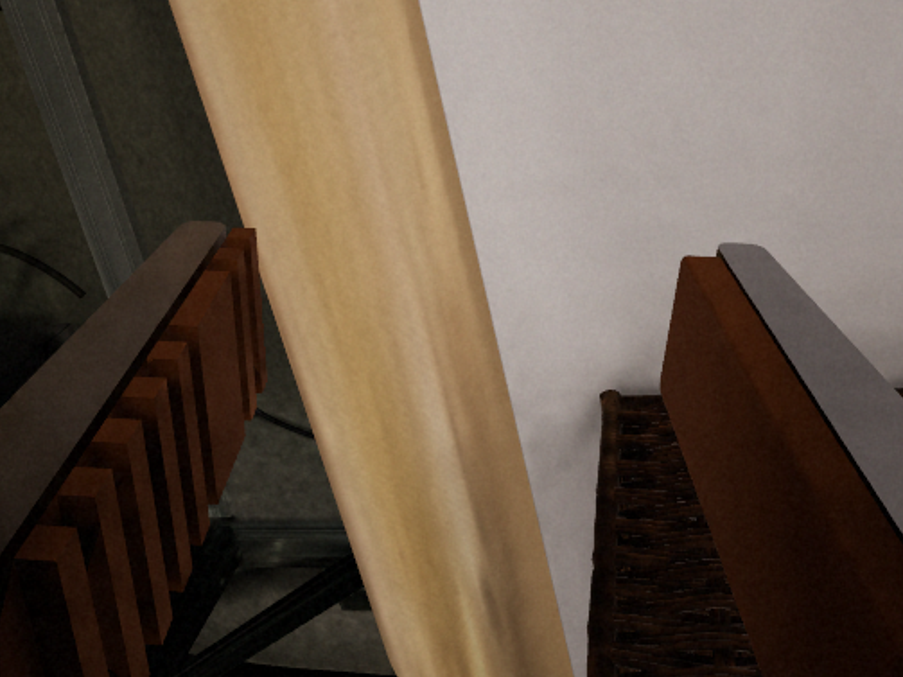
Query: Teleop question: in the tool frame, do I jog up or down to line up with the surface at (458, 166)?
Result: down
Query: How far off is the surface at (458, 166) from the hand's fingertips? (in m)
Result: about 0.184m
